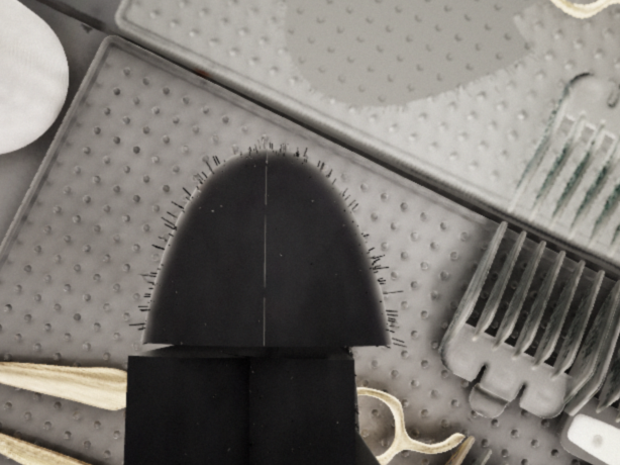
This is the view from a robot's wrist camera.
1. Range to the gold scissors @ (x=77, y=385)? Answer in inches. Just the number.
10.2
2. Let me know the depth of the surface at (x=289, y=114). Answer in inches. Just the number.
10.6
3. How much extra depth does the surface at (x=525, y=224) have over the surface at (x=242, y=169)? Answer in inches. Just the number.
6.8
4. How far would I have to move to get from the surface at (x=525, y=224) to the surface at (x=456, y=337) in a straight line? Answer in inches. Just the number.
1.9
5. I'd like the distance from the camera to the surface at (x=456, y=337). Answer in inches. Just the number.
10.1
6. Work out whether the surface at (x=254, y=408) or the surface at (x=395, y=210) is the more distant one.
surface at (x=395, y=210)
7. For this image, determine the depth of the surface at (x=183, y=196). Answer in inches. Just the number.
10.4
